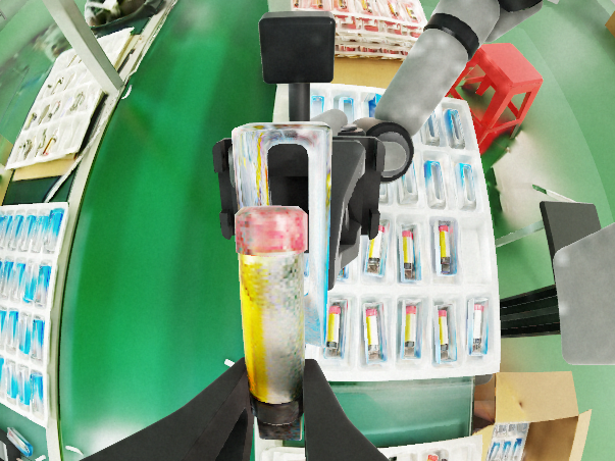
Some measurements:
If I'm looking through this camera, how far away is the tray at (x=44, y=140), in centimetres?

About 57.1 cm

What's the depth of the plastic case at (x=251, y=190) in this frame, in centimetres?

About 9.7 cm

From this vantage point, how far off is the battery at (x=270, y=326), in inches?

About 2.6 in

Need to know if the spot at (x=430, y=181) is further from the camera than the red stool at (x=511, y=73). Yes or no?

No

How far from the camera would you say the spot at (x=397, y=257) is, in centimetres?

About 42.2 cm

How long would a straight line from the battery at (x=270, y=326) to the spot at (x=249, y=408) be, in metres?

About 0.028 m

